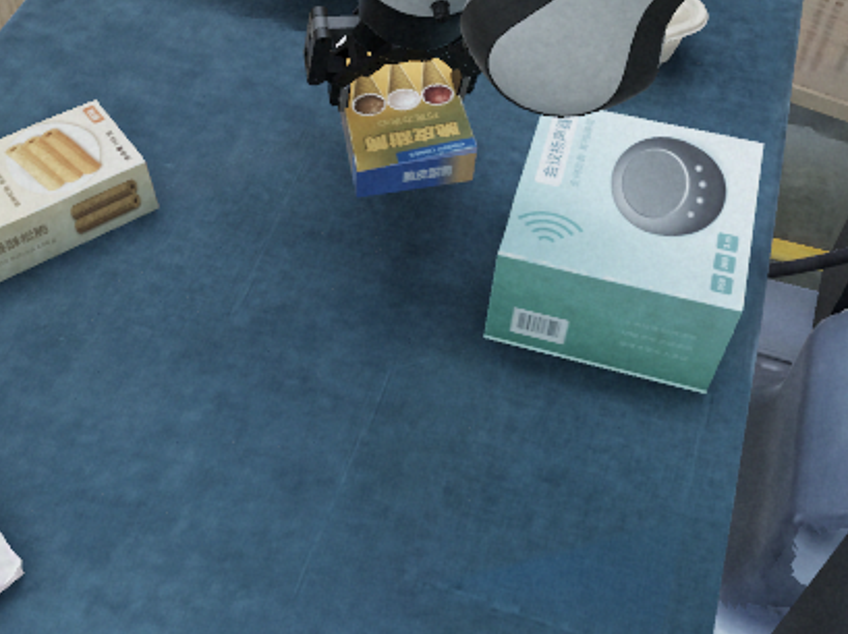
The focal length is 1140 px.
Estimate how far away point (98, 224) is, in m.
0.881
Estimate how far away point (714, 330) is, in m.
0.749
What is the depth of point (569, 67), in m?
0.537
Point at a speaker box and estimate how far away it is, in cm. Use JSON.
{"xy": [672, 235], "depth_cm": 76.8}
